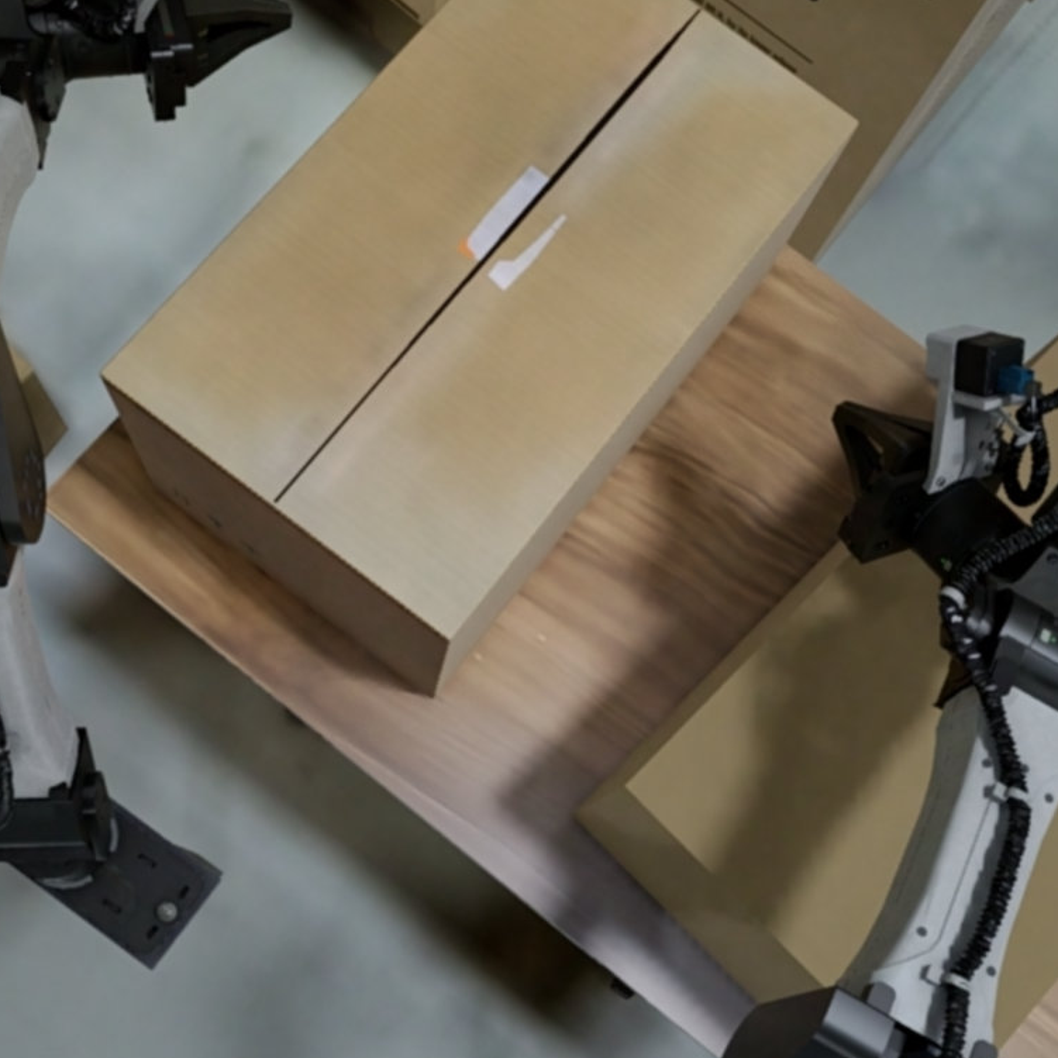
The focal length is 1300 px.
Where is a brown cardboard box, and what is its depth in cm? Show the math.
Pixel: (557, 268)
Opposite edges: (308, 149), (653, 419)
Apparent span = √((653 - 308)² + (419 - 149)²) = 438 px
Real span ≈ 30.3 cm
Depth = focal length · real span / apparent span = 1300 · 30.3 / 438 = 89.9 cm
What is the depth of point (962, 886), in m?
0.600
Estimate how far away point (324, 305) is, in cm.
85.8
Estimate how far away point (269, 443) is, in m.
0.832
